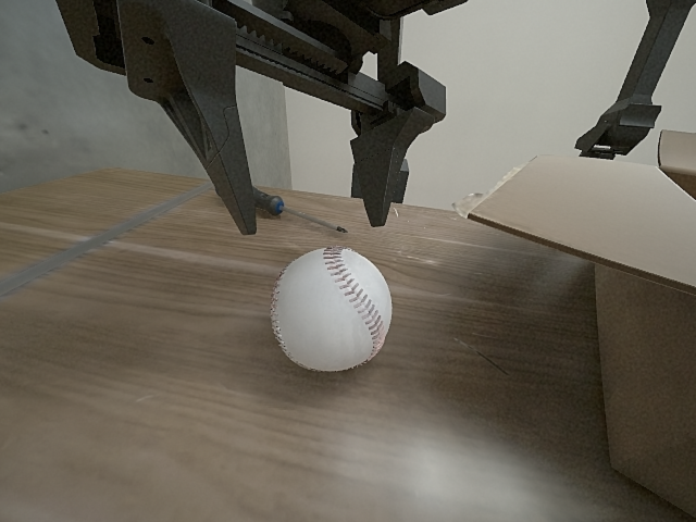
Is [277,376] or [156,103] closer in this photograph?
[277,376]

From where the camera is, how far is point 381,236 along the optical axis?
0.978 feet

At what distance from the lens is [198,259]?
23.5 cm

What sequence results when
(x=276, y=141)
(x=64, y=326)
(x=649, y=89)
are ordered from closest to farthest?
1. (x=64, y=326)
2. (x=649, y=89)
3. (x=276, y=141)

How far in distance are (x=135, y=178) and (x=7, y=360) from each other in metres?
0.366

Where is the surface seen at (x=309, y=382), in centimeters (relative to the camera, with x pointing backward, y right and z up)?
(-14.4, -2.4, -7.5)

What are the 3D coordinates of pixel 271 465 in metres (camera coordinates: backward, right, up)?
(-0.111, -0.036, -0.097)

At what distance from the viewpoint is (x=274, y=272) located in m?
0.227

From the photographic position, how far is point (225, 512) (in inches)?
3.87

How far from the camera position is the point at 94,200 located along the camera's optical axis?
0.325 meters

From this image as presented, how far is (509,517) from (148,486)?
0.159m

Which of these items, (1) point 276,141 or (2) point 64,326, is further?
(1) point 276,141

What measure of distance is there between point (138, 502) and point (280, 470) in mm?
58

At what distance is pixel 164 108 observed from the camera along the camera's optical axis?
108 mm

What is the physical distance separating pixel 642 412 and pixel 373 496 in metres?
0.137

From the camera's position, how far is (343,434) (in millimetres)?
123

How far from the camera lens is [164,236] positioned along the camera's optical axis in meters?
0.265
